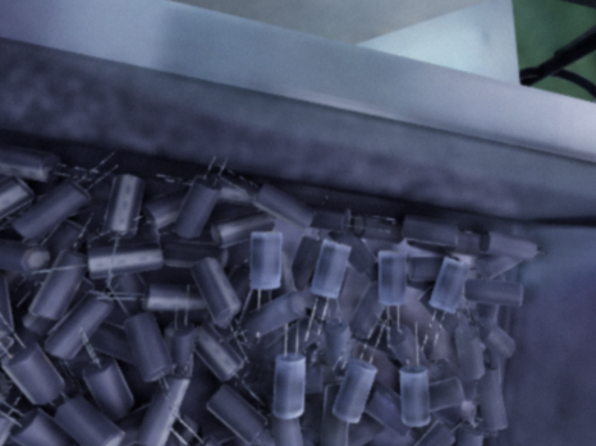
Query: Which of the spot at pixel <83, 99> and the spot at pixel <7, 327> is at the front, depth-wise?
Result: The spot at pixel <83, 99>
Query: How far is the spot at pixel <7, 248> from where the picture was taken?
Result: Around 19.1 cm
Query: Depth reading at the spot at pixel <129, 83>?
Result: Around 9.7 cm
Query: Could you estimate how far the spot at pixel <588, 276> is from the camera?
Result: Around 16.4 cm
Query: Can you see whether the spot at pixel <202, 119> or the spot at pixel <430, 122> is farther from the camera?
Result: The spot at pixel <202, 119>
